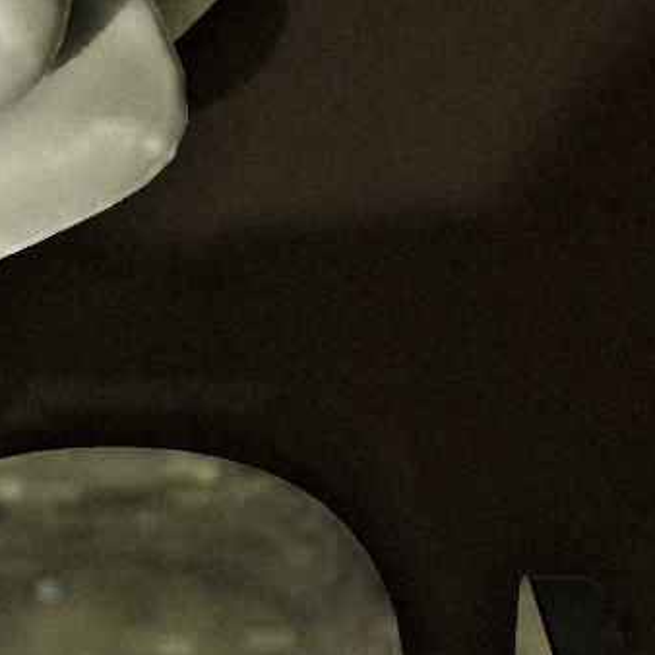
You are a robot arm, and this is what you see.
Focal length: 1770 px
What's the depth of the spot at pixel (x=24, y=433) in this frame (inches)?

7.2

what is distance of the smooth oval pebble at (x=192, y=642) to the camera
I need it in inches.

6.6

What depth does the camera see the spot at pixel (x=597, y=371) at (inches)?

7.5

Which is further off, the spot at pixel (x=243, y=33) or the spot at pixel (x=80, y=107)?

spot at pixel (x=243, y=33)

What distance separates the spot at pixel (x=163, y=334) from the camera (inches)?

7.3

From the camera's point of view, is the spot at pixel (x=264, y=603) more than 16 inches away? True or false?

False.

